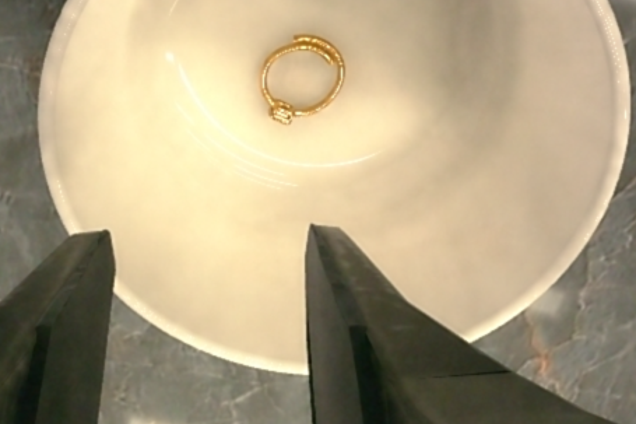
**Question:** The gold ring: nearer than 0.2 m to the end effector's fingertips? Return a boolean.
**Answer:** true

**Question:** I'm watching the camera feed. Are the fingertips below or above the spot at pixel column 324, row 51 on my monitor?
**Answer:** below

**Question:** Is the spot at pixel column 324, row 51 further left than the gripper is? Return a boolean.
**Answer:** false

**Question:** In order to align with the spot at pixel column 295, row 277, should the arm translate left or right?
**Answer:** right

